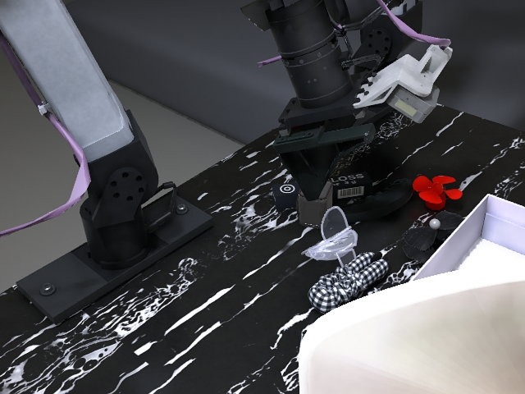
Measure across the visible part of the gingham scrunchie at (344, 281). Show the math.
True size ≈ 3.2 cm
Edge pixels: (341, 267), (358, 294)
Size in pixels = √((358 − 341)² + (294 − 267)²) = 32 px
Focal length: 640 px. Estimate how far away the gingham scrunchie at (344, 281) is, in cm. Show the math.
Distance from the camera = focal length × true size / size in pixels = 640 × 3.2 / 32 = 64.0 cm
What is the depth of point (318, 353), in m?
0.28
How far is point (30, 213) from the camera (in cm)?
153.0
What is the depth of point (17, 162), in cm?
171.8
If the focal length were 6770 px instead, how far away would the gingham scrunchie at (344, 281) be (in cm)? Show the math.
Distance from the camera = focal length × true size / size in pixels = 6770 × 3.2 / 32 = 677.0 cm
